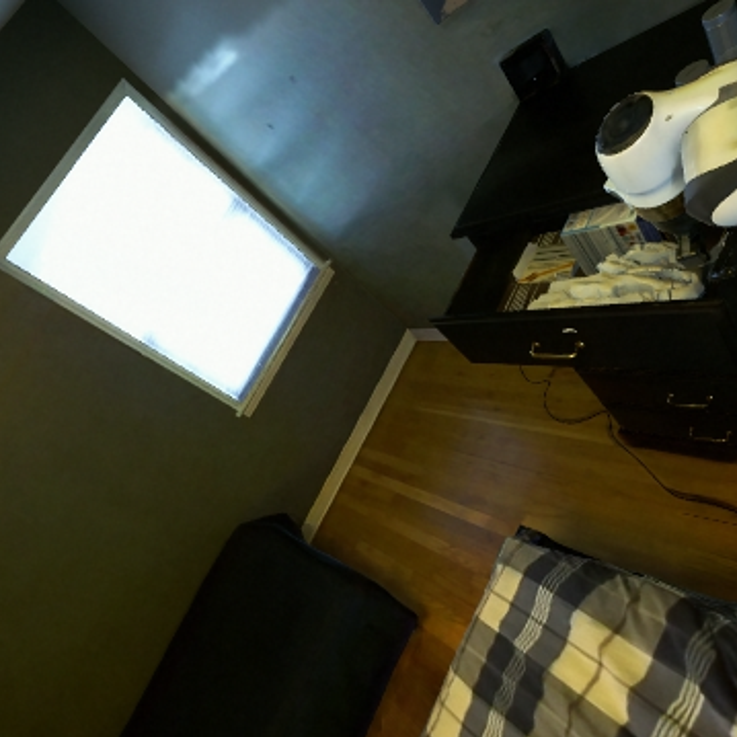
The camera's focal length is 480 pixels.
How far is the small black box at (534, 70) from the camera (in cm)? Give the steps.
Physical size ≈ 12.4 cm
Edges: (521, 43), (544, 90)
Size in the image = √((544 − 521)² + (90 − 43)²) = 52 px
Depth = focal length × physical size ÷ size in the image = 480 × 12.4 ÷ 52 = 114.5 cm
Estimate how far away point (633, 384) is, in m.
1.43
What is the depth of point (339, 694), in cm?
180.4
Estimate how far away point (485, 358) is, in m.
1.18
